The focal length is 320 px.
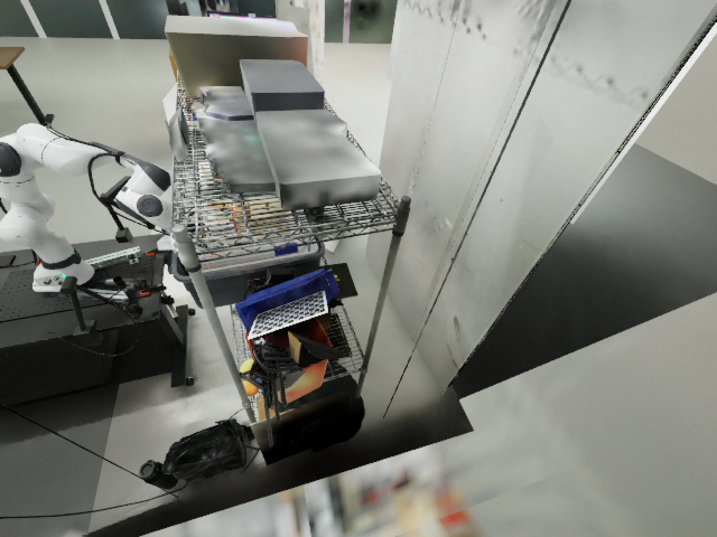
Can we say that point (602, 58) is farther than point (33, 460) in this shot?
No

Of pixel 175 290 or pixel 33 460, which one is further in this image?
pixel 175 290

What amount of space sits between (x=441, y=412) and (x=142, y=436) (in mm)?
1710

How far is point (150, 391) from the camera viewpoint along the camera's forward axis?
189.7 centimetres

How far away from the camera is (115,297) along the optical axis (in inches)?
55.99

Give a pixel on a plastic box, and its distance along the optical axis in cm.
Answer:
(300,250), 142.4 cm

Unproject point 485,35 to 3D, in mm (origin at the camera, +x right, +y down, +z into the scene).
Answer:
(473, -868, 1183)

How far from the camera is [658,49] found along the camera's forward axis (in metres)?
0.74

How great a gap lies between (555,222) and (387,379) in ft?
4.69

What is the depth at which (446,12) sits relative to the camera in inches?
52.96

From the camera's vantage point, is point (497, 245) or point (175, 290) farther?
point (175, 290)

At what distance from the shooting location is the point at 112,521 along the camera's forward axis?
1.48 meters

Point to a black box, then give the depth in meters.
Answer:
[314, 352], 1.073 meters

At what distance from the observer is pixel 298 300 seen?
1.28 m

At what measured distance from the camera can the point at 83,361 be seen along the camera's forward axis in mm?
1799

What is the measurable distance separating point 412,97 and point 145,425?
231.7cm

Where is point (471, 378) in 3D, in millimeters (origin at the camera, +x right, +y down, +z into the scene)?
(761, 746, 2153)

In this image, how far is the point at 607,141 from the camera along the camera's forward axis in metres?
0.88

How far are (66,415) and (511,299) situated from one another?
2.40 meters

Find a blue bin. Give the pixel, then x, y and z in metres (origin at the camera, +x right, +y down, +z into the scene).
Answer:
(289,294), at (-0.277, 0.106, 1.279)
